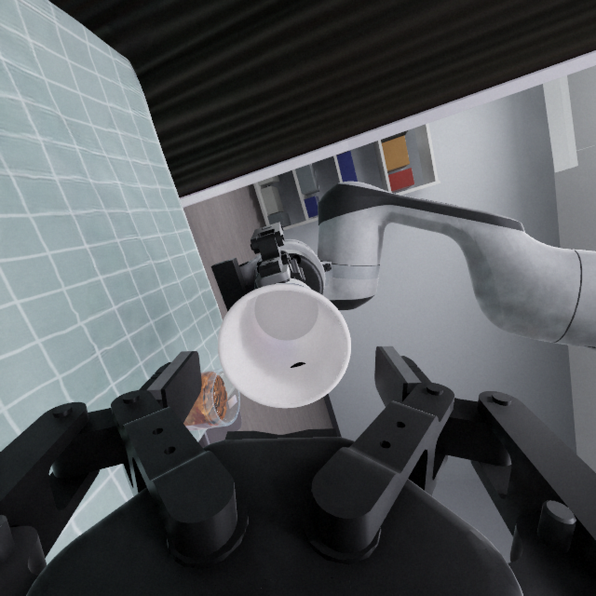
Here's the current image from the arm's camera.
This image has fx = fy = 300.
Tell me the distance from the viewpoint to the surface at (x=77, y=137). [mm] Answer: 376 mm or so.
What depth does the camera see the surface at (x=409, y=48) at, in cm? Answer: The surface at (x=409, y=48) sits about 60.1 cm away.
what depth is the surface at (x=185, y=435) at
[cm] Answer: Roughly 7.5 cm from the viewpoint.
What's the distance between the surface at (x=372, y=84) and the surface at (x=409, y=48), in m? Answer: They're about 0.087 m apart.
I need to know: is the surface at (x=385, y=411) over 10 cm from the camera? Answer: no
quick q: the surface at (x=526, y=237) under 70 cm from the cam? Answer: yes
